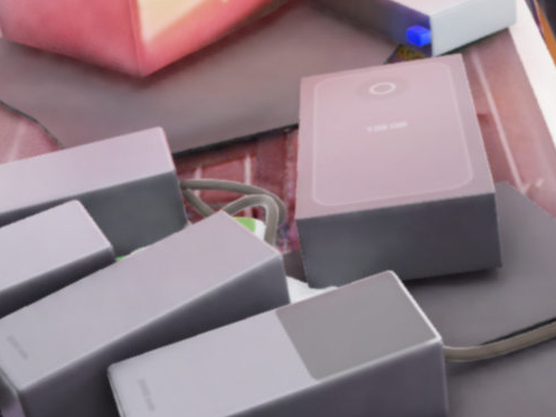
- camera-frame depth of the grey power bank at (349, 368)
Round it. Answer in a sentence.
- Measured from the camera, the grey power bank at (349, 368) is 48 centimeters away.
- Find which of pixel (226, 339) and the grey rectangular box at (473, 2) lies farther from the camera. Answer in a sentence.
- Between pixel (226, 339) and the grey rectangular box at (473, 2), the more distant from the lens is the grey rectangular box at (473, 2).
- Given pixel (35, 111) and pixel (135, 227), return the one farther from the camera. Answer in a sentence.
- Out of pixel (35, 111) and pixel (135, 227), the one further from the camera is pixel (35, 111).
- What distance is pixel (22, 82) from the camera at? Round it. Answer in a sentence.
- Pixel (22, 82) sits 86 centimeters from the camera.
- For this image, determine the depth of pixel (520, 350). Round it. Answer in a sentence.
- The distance between the camera and pixel (520, 350) comes out to 55 centimeters.
